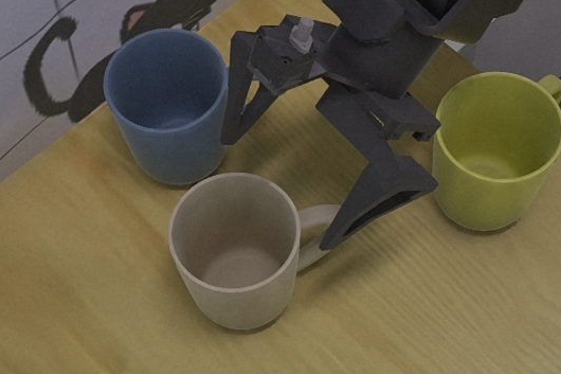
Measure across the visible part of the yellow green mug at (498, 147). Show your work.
Real span ≈ 11.4 cm
Opposite edges: (495, 228), (501, 72)
Apparent span = sqrt((501 - 495)^2 + (228 - 72)^2) = 156 px
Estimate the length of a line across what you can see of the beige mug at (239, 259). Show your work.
Real span ≈ 10.9 cm
Opposite edges: (217, 322), (269, 180)
Apparent span = sqrt((269 - 217)^2 + (322 - 180)^2) = 151 px
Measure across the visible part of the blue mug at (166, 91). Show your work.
Real span ≈ 11.5 cm
Opposite edges: (166, 28), (166, 183)
Apparent span = 183 - 28 = 155 px
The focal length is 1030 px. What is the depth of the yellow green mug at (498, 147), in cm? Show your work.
Depth = focal length * real span / apparent span = 1030 * 11.4 / 156 = 75.3 cm
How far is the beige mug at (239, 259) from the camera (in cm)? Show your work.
Depth = focal length * real span / apparent span = 1030 * 10.9 / 151 = 74.4 cm
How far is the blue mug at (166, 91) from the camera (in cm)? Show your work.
Depth = focal length * real span / apparent span = 1030 * 11.5 / 155 = 76.4 cm
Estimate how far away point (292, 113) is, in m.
0.835
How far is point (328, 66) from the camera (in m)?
0.579
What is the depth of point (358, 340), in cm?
75.5
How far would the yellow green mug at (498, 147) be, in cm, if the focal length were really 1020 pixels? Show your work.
Depth = focal length * real span / apparent span = 1020 * 11.4 / 156 = 74.5 cm
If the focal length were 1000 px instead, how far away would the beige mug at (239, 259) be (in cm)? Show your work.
Depth = focal length * real span / apparent span = 1000 * 10.9 / 151 = 72.2 cm
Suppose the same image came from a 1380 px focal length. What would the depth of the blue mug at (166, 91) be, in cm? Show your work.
Depth = focal length * real span / apparent span = 1380 * 11.5 / 155 = 102.4 cm
